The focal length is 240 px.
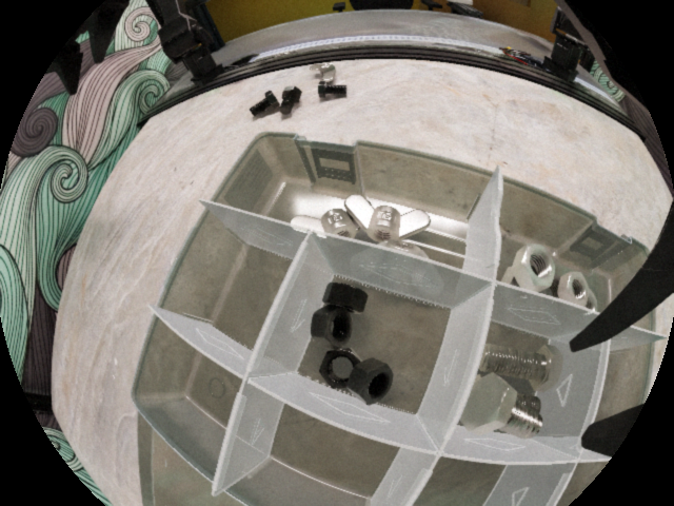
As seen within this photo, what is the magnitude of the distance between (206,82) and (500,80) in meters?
0.54

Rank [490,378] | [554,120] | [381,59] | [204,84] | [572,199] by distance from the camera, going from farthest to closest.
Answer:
[204,84] → [381,59] → [554,120] → [572,199] → [490,378]

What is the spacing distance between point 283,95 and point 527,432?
0.34 metres

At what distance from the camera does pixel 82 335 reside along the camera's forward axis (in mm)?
171

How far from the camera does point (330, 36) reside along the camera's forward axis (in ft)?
1.12

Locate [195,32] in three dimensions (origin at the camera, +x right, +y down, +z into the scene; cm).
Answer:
(-26.6, -41.4, 24.4)

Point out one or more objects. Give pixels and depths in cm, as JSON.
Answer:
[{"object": "black fastener", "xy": [365, 381], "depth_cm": 9.5}, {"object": "black nut", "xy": [325, 316], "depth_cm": 11.0}, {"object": "silver nut", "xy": [544, 267], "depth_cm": 9.4}, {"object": "silver screw", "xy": [519, 419], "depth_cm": 6.1}]

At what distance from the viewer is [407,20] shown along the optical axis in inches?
14.06

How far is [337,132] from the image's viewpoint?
0.20 meters

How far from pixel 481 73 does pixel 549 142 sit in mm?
153

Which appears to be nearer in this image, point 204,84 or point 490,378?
point 490,378

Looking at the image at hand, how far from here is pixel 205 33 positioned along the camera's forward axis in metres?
0.27

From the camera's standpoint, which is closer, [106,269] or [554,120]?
[554,120]

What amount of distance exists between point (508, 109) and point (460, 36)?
0.984ft

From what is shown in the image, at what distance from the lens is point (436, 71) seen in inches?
9.04

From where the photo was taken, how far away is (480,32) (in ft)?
1.00

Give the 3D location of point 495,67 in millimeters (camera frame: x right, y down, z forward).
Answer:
(243, -284, 224)

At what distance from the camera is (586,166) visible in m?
0.14
